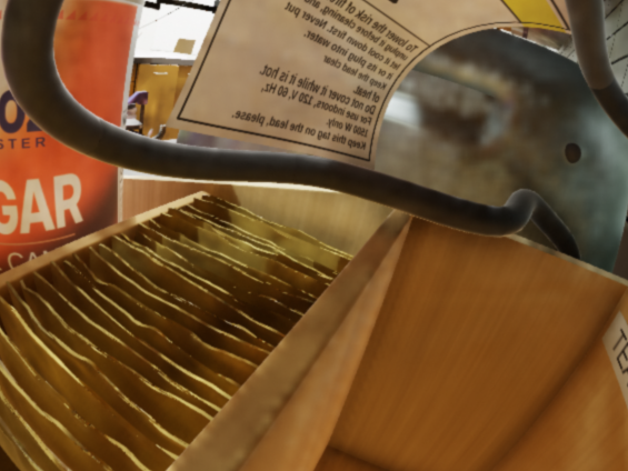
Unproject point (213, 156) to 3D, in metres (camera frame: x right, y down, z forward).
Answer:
(-0.024, -0.018, 0.084)

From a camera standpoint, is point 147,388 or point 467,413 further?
point 467,413

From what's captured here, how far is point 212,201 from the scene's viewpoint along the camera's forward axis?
0.450 feet

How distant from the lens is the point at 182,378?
6.8 cm

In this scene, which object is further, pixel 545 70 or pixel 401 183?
pixel 545 70

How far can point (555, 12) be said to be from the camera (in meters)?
0.061

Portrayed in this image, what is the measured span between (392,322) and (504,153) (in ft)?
0.250

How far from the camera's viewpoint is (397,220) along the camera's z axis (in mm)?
102

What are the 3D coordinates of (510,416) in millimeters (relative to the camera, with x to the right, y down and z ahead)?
(77, 73, 124)

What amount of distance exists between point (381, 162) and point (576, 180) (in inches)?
3.13

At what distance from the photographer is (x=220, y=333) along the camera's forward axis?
0.080 metres

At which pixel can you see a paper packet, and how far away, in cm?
(5, 437), 4.6 cm

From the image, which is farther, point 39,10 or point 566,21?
point 566,21

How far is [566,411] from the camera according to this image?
99 mm

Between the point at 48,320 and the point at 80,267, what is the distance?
2.0 cm

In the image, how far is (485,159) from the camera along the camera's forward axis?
131 mm

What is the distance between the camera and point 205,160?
8.3 cm

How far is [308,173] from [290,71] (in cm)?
2.6
